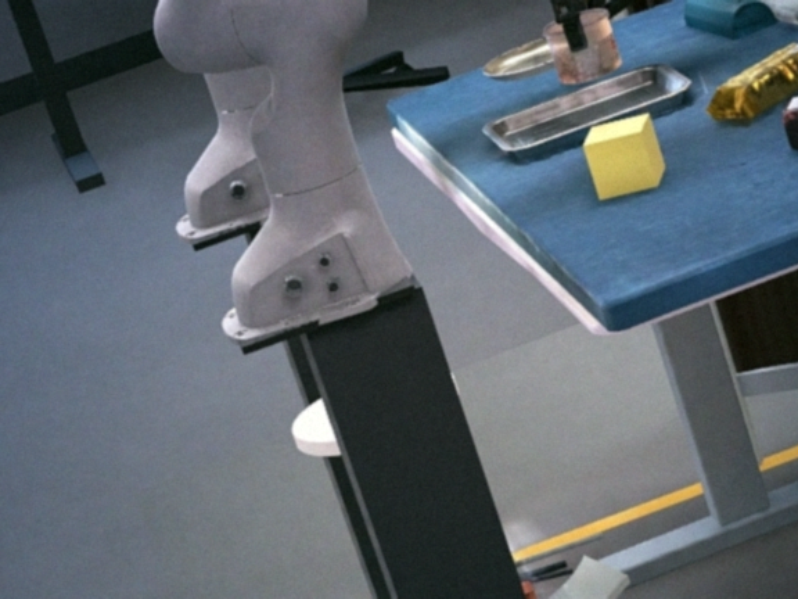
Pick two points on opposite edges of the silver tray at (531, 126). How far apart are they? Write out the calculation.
Actual span ≈ 25.3 cm
Edge pixels: (497, 144), (685, 76)
Apparent span = √((685 − 497)² + (144 − 76)²) = 200 px
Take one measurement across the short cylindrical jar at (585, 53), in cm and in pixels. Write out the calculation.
Actual span ≈ 7.7 cm
Edge pixels: (554, 63), (616, 45)
Apparent span = √((616 − 554)² + (63 − 45)²) = 65 px
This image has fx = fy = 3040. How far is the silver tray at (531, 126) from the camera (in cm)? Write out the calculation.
Depth = focal length × actual span / apparent span = 3040 × 25.3 / 200 = 384.6 cm
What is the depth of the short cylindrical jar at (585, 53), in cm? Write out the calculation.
Depth = focal length × actual span / apparent span = 3040 × 7.7 / 65 = 360.1 cm
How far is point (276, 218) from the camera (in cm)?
339.5
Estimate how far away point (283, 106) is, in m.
3.328
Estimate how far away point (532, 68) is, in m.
3.753
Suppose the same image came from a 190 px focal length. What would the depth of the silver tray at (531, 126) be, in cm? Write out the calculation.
Depth = focal length × actual span / apparent span = 190 × 25.3 / 200 = 24.0 cm
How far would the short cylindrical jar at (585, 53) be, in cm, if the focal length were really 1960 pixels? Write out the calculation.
Depth = focal length × actual span / apparent span = 1960 × 7.7 / 65 = 232.2 cm
